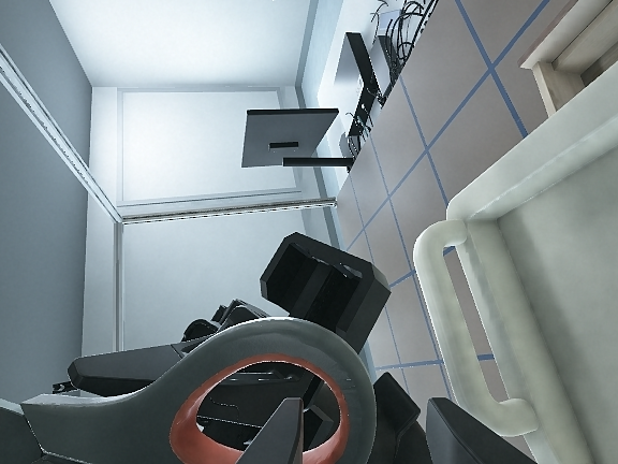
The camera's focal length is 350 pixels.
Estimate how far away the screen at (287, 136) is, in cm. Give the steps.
Actual size ≈ 46.9 cm
Opposite edges: (243, 135), (360, 140)
Size in the image = √((360 - 243)² + (140 - 135)²) = 117 px
Depth = focal length × actual size / size in the image = 350 × 46.9 / 117 = 140.3 cm
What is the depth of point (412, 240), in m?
0.96
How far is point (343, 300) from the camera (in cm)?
17.1
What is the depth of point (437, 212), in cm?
83.4
